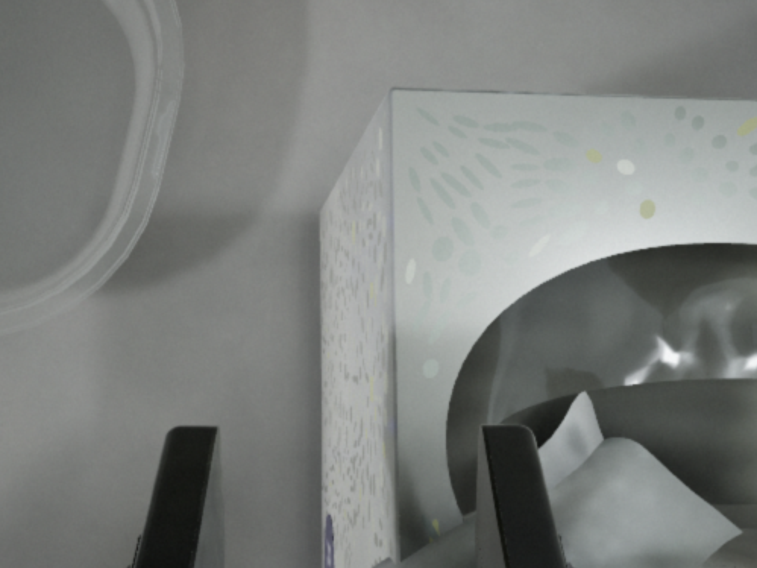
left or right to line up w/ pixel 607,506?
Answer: right
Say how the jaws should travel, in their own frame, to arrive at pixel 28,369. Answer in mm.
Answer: Go 82 mm left, 56 mm down and 135 mm forward.
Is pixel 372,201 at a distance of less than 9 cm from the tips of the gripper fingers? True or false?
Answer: true
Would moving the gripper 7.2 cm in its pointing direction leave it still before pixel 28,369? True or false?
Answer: true
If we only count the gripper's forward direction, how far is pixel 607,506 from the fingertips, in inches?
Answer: Estimated 0.4 in.
